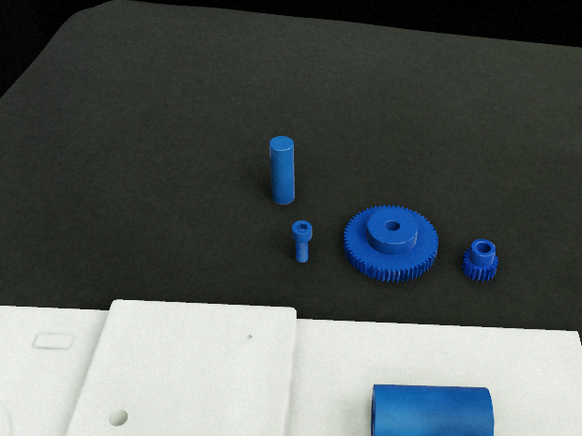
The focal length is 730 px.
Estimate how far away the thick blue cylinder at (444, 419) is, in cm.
35.6
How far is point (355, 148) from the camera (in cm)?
56.5
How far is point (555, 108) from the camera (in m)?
0.62
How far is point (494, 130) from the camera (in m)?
0.59
